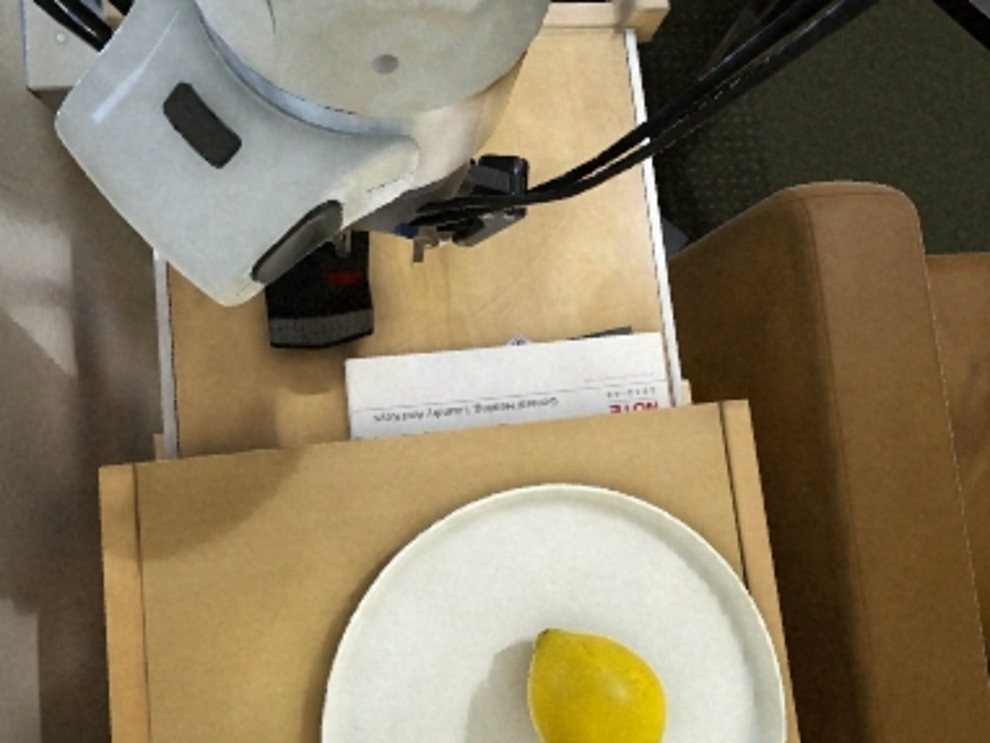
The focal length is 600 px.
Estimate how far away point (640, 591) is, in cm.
35.9
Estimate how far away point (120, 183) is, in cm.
15.1
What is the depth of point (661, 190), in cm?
117.4
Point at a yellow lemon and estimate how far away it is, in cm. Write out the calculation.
Location: (585, 702)
Endpoints: (528, 701), (664, 713)
Size in the image = sqrt((664 - 528)^2 + (713 - 701)^2) = 137 px
Actual size ≈ 6.7 cm
Depth = focal length * actual size / size in the image = 600 * 6.7 / 137 = 29.3 cm
